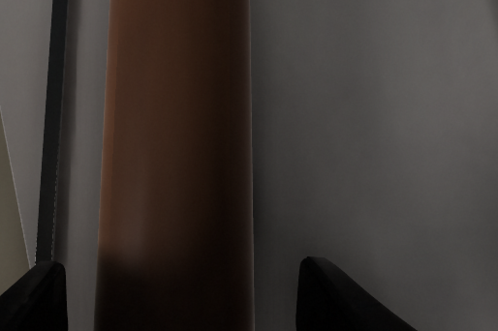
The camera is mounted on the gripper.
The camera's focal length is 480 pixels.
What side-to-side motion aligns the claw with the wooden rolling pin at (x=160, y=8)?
left by 0.005 m
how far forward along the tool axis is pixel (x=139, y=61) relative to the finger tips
about 0.016 m
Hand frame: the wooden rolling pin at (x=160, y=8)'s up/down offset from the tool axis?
up by 0.067 m
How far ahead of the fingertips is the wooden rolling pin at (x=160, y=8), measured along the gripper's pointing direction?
about 0.021 m
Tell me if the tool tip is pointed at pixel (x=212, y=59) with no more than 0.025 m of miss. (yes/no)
no
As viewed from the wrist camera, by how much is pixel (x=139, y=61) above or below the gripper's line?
up by 0.055 m
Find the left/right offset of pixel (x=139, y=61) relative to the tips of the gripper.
left by 0.011 m
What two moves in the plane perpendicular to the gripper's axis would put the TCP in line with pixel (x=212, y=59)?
right by 0.007 m; up by 0.055 m
